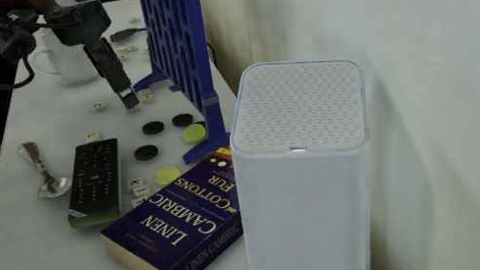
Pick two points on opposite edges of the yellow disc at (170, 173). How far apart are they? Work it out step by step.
True size: about 3.2 cm
Opposite edges: (155, 179), (179, 171)
Size in pixels = sqrt((179 - 155)^2 + (179 - 171)^2) = 25 px
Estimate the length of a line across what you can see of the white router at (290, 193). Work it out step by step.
True size: about 10.0 cm
Opposite edges: (237, 194), (369, 192)
Size in pixels = sqrt((369 - 237)^2 + (194 - 192)^2) = 132 px
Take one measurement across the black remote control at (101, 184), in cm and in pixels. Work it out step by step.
True size: about 6.1 cm
Opposite edges: (71, 184), (120, 184)
Size in pixels = 120 - 71 = 49 px
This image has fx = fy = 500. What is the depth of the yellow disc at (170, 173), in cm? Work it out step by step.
Depth = focal length * true size / size in pixels = 500 * 3.2 / 25 = 64.0 cm
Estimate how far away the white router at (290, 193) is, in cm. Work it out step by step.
Depth = focal length * true size / size in pixels = 500 * 10.0 / 132 = 37.9 cm
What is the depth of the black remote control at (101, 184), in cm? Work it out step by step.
Depth = focal length * true size / size in pixels = 500 * 6.1 / 49 = 62.2 cm
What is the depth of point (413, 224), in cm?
43.7
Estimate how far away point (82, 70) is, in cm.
90.0
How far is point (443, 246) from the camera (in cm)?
39.5
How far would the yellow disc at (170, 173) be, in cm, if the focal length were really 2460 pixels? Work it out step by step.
Depth = focal length * true size / size in pixels = 2460 * 3.2 / 25 = 314.9 cm
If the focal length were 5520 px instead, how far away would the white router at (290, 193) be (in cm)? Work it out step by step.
Depth = focal length * true size / size in pixels = 5520 * 10.0 / 132 = 418.2 cm
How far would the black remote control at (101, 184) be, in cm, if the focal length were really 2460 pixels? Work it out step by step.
Depth = focal length * true size / size in pixels = 2460 * 6.1 / 49 = 306.2 cm
